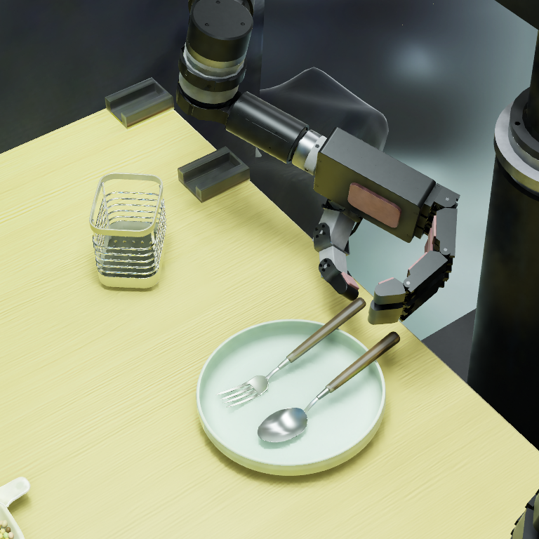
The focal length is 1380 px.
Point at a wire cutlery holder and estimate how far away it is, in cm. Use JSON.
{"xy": [128, 252], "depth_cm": 170.8}
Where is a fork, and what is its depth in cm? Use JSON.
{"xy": [354, 306], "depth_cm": 158.5}
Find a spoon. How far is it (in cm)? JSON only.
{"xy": [286, 419], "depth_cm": 153.0}
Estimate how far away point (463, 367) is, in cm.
204.8
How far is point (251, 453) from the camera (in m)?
1.499
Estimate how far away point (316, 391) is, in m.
1.563
